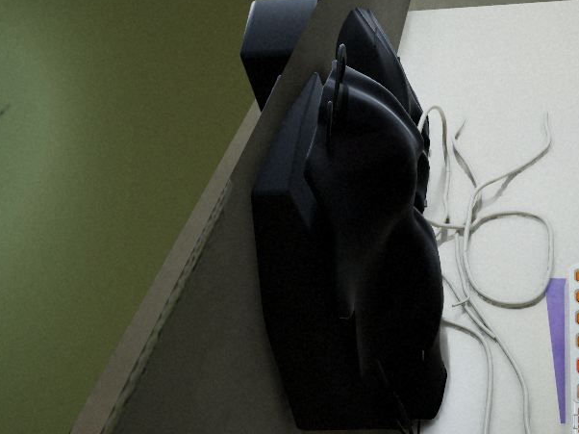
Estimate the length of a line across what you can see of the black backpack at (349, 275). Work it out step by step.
Actual size ≈ 41.0 cm
Edge pixels: (329, 75), (366, 430)
Apparent size = sqrt((366 - 329)^2 + (430 - 75)^2) = 357 px
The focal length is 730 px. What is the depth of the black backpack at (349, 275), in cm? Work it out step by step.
Depth = focal length * actual size / apparent size = 730 * 41.0 / 357 = 83.8 cm
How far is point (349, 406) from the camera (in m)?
0.814
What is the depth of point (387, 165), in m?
0.800
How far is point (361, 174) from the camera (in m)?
0.768
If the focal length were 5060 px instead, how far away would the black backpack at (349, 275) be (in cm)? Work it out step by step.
Depth = focal length * actual size / apparent size = 5060 * 41.0 / 357 = 581.1 cm
